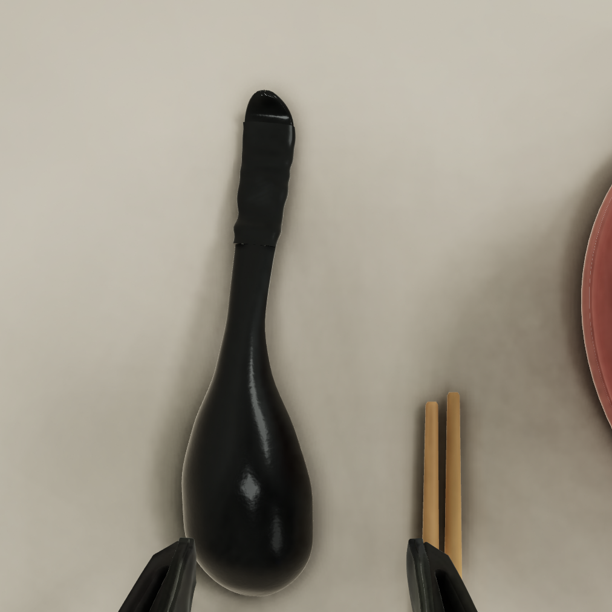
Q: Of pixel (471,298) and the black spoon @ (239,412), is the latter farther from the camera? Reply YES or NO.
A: NO
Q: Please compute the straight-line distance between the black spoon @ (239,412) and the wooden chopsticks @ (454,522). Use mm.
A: 74
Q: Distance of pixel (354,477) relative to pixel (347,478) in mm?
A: 2
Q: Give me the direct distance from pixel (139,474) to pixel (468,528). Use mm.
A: 104
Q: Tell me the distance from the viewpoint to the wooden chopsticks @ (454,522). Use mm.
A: 189
